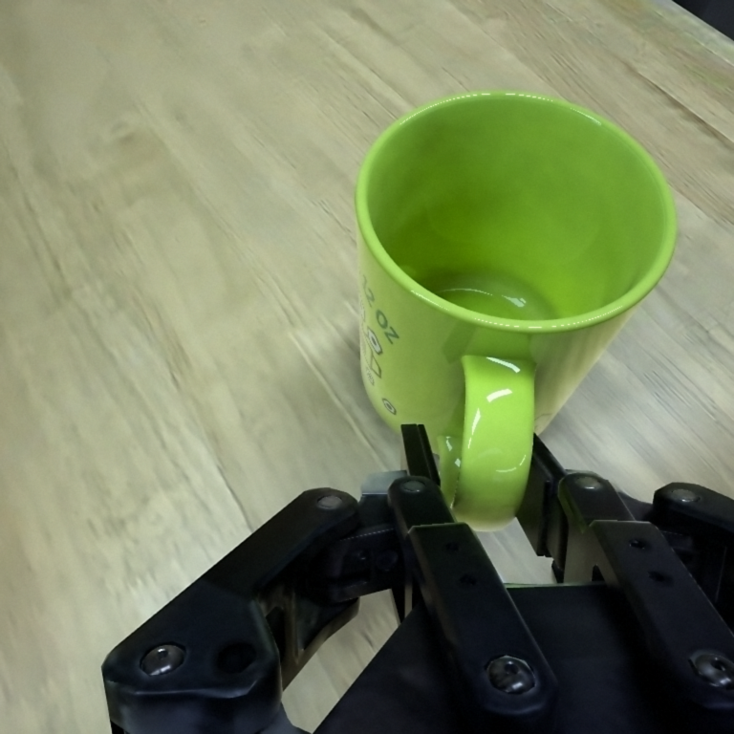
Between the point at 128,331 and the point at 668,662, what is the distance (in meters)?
0.228

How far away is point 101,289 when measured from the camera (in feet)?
0.833

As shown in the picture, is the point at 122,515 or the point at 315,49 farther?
the point at 315,49

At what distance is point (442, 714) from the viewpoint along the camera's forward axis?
0.235 feet

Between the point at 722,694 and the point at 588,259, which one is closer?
the point at 722,694

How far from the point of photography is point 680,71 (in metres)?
0.326

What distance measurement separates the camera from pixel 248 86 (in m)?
0.319

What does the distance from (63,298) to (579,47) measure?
317 mm

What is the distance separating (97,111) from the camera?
1.014 feet

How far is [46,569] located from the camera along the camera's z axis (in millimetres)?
198

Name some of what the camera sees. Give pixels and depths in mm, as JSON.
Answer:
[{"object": "green mug", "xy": [473, 329], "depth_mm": 136}]

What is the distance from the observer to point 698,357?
0.238 meters

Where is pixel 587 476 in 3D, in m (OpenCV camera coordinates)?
(0.050, 0.025, 0.129)

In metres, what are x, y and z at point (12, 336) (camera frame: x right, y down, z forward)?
(-0.151, -0.013, 0.242)

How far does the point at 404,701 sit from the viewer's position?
7.4 cm

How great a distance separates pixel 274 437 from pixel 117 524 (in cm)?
6.4

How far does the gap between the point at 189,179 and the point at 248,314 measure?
0.089 m

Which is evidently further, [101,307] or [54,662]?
[101,307]
